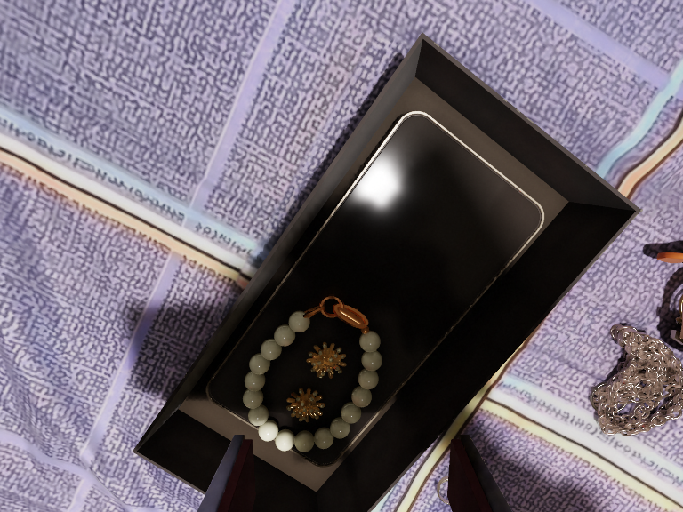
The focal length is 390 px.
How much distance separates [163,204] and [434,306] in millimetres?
134

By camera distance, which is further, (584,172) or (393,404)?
(393,404)

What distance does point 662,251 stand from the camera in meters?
0.179

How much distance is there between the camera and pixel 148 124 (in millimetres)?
171

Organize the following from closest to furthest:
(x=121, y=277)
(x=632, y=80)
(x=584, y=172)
1. (x=584, y=172)
2. (x=632, y=80)
3. (x=121, y=277)

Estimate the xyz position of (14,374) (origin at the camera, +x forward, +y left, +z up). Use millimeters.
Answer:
(196, 165, -60)

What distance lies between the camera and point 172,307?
19.1cm

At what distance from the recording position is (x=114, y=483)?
206mm

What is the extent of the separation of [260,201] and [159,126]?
54 mm

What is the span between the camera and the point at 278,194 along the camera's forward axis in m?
0.179

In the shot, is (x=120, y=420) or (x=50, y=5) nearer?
(x=50, y=5)

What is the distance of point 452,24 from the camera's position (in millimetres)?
159

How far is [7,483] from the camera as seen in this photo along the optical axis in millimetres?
210

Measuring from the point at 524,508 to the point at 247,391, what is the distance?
163 mm

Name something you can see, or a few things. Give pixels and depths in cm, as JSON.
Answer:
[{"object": "gold cluster earring", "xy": [307, 403], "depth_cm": 18.4}, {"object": "beaded bracelet", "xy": [341, 427], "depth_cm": 18.2}]

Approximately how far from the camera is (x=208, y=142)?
6.83 inches

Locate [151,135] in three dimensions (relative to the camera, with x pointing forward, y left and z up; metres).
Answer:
(0.173, 0.085, 0.054)

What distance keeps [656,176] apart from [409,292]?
4.63 inches
